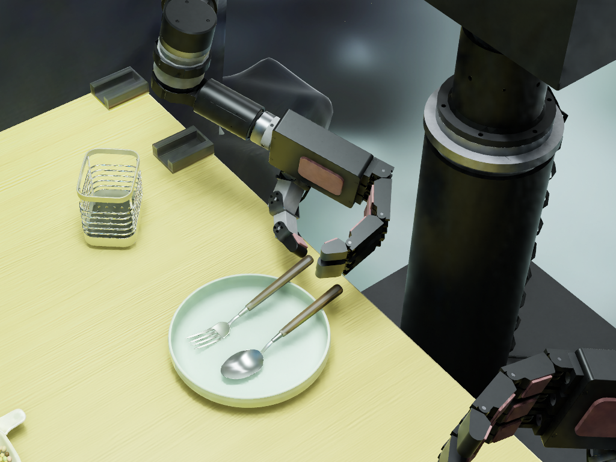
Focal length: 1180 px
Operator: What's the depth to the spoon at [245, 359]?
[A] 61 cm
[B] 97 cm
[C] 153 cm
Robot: C
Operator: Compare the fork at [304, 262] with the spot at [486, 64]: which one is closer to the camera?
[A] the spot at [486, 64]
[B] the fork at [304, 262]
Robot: A
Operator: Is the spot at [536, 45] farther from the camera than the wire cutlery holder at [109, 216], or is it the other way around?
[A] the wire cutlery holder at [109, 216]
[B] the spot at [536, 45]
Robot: A
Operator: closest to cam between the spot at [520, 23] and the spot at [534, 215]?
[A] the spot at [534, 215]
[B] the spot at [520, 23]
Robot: B
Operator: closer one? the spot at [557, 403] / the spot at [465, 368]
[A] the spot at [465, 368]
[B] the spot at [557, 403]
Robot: B
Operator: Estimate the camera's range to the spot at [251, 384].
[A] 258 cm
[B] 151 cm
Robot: B
